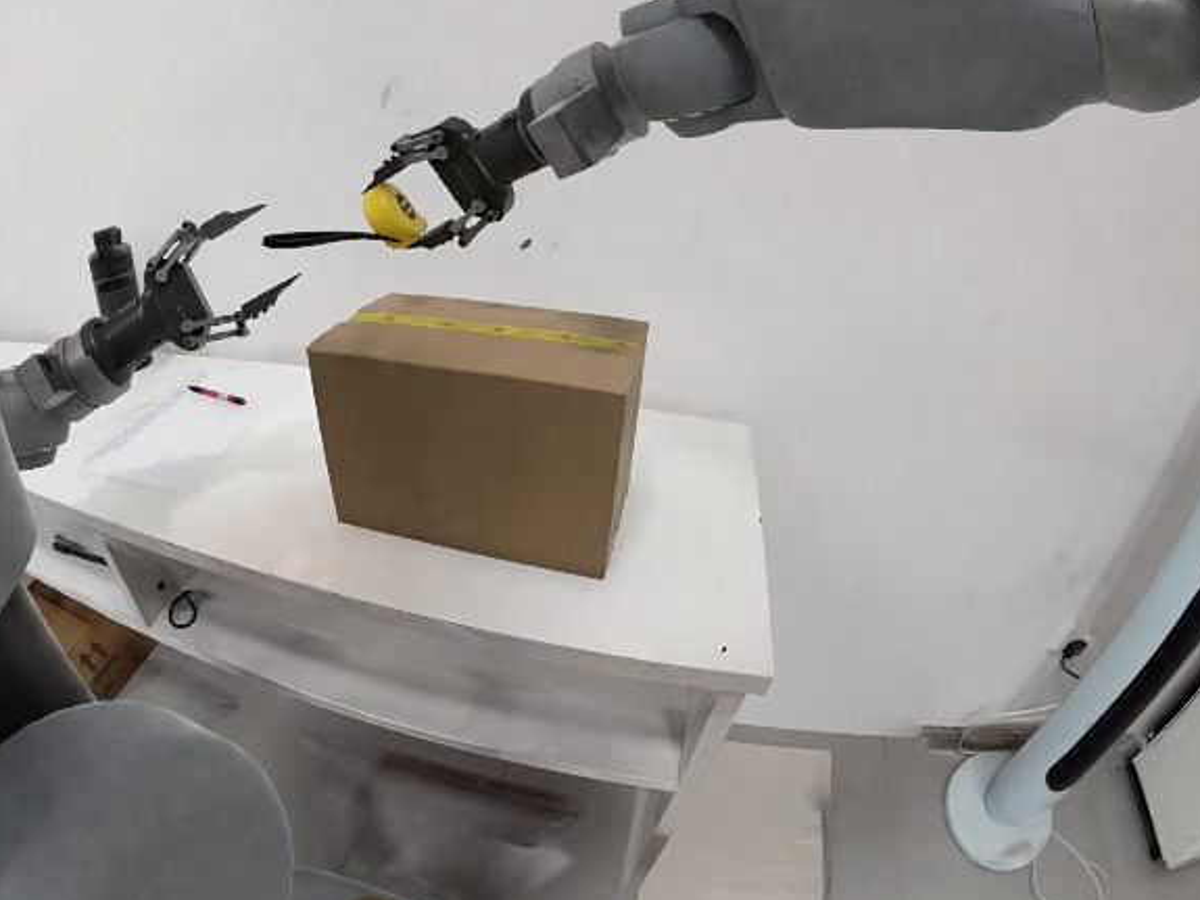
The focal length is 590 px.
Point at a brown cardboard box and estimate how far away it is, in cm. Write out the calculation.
Pixel: (414, 406)
Opposite edges: (317, 412), (634, 451)
Size in pixels = √((634 - 317)² + (451 - 412)²) = 319 px
Actual size ≈ 26.9 cm
Depth = focal length · actual size / size in pixels = 590 · 26.9 / 319 = 49.8 cm
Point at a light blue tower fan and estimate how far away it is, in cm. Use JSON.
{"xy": [1086, 721], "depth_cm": 64.2}
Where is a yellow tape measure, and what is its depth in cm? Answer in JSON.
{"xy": [389, 224], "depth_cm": 46.2}
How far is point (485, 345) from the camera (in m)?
0.46
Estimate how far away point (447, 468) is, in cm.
47.8
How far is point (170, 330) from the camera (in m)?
0.43
